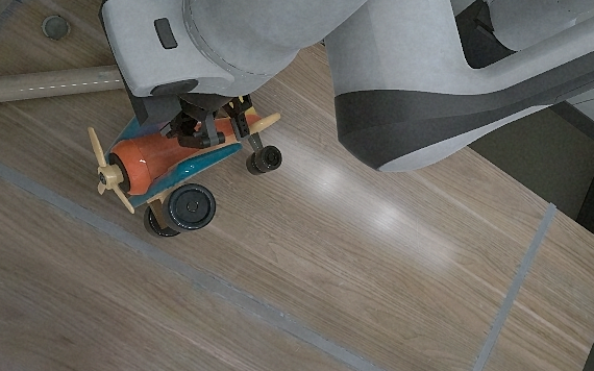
In this image, which is closer: the cardboard tube at (71,80) or the spot at pixel (486,145)?
The cardboard tube at (71,80)
Is it the spot at pixel (415,245) or the spot at pixel (90,342) that's closer to the camera?
The spot at pixel (90,342)
So how far away from us is the spot at pixel (257,80) in this picture?
Roughly 285 millimetres
how far away is the metal lid at (53,25) from the camera in this shot
Roughly 626 millimetres
What's the z-distance of the spot at pixel (567,82) from the camera?
Roughly 209 millimetres
